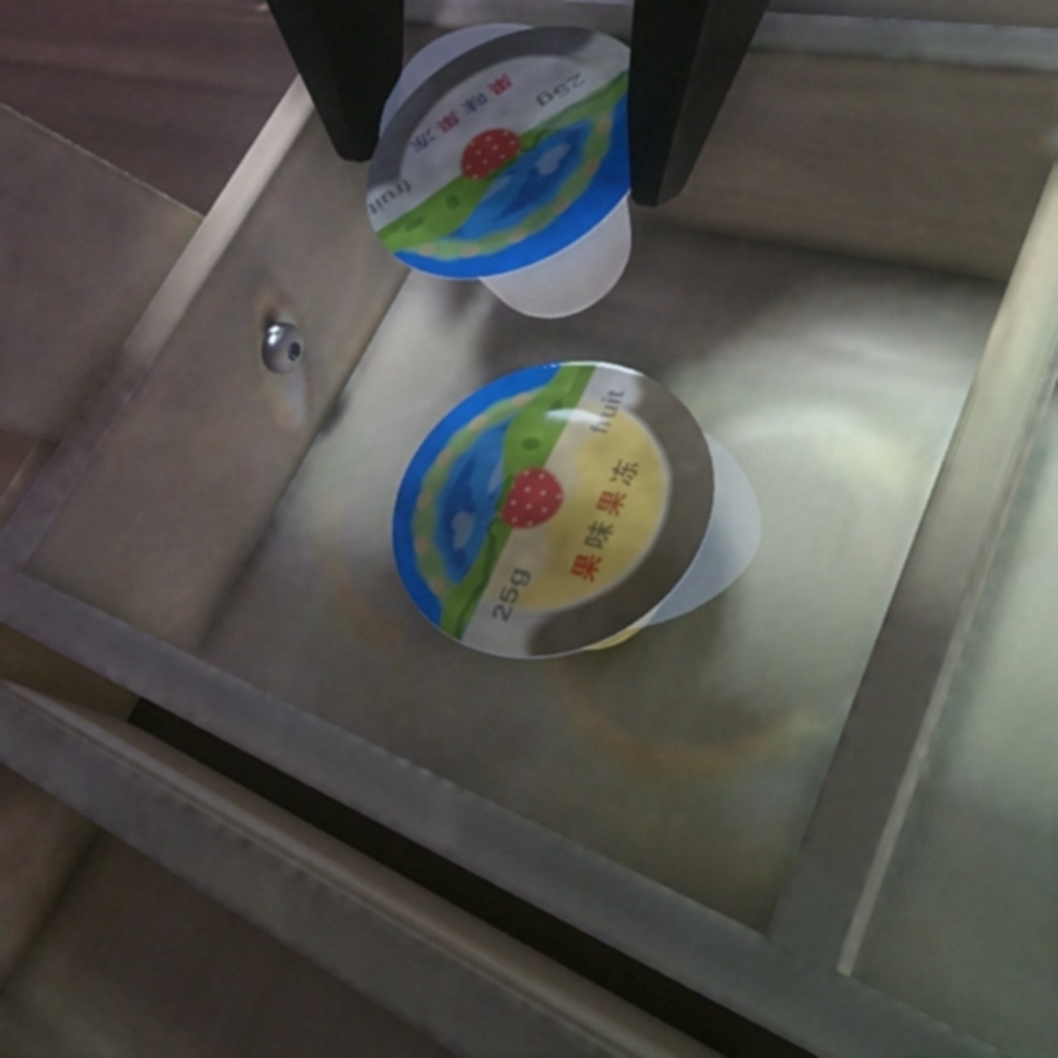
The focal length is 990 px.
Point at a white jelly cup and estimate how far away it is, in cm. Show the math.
Location: (484, 124)
Edge pixels: (498, 23), (498, 297)
Size in the image = 297 − 23 = 274 px
Physical size ≈ 4.6 cm
Depth = focal length × physical size / size in the image = 990 × 4.6 / 274 = 16.6 cm
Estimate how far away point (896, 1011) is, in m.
0.094
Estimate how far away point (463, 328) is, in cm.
20.7
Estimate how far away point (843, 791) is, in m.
0.104
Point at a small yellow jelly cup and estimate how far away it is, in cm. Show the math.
Location: (657, 504)
Edge pixels: (402, 580), (717, 440)
Size in the image = √((717 − 402)² + (580 − 440)²) = 345 px
Physical size ≈ 5.0 cm
Depth = focal length × physical size / size in the image = 990 × 5.0 / 345 = 14.3 cm
